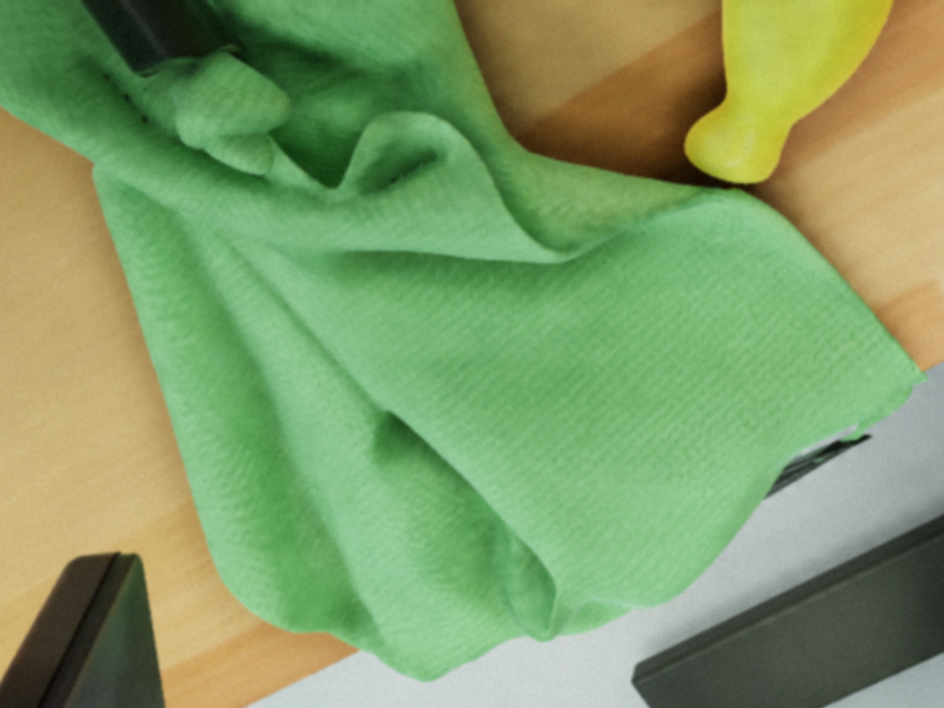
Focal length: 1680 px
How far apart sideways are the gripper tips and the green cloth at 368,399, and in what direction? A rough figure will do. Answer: left 4 cm
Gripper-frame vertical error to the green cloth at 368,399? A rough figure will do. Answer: down 3 cm
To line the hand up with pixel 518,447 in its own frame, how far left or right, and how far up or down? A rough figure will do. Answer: left 2 cm / down 4 cm
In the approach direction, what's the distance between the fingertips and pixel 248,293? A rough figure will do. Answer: 13 cm
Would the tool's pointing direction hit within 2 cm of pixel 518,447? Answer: no
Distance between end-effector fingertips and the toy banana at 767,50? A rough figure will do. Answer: 12 cm
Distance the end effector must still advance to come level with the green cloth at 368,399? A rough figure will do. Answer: 12 cm
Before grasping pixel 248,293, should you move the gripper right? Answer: no
